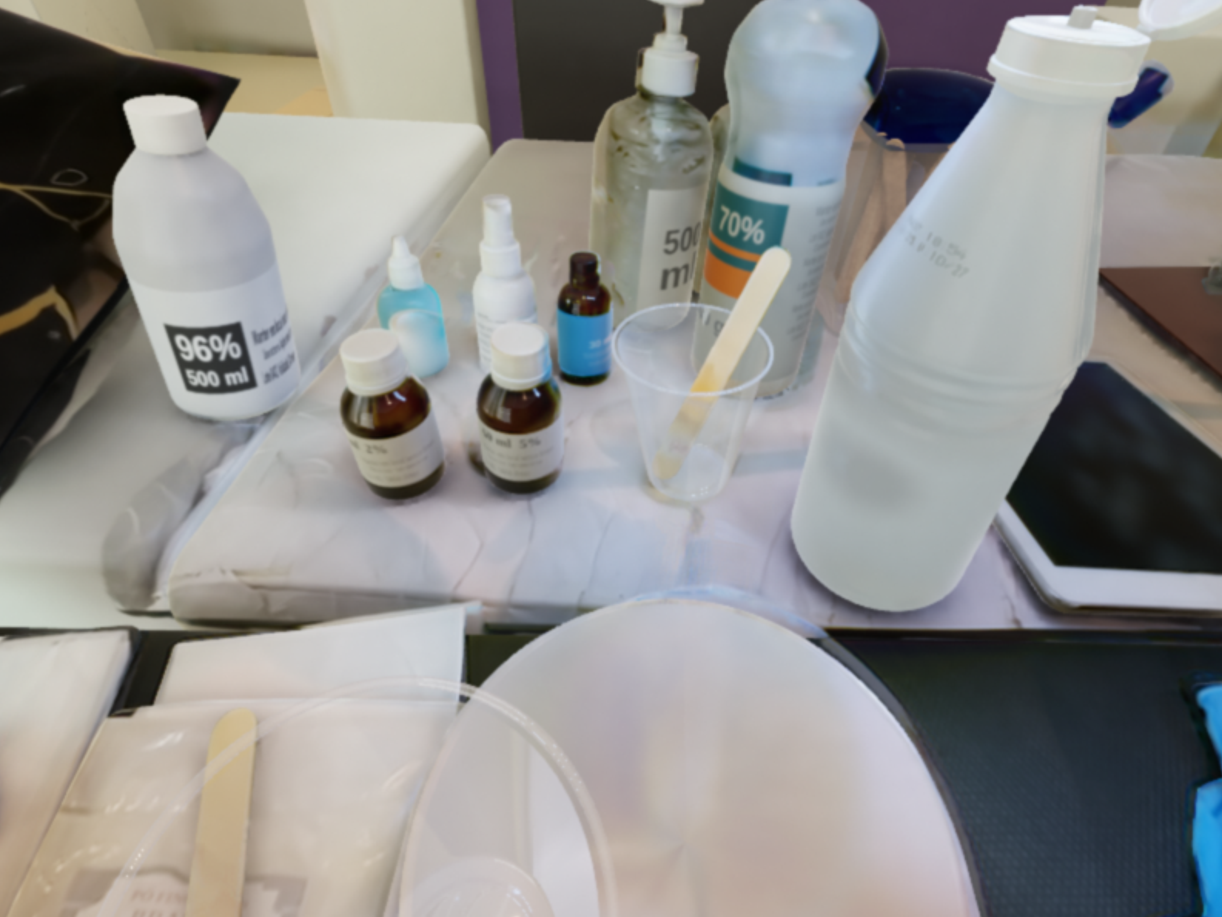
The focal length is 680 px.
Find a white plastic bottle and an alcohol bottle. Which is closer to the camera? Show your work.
White plastic bottle: at (1010, 247), depth ~ 19.6 cm
Alcohol bottle: at (207, 292), depth ~ 34.5 cm
Comparison: 19.6 < 34.5
Answer: white plastic bottle
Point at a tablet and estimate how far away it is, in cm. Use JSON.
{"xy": [1110, 546], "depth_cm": 31.6}
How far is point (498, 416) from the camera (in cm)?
31.5
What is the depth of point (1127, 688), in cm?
25.0
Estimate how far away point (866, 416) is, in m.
0.244
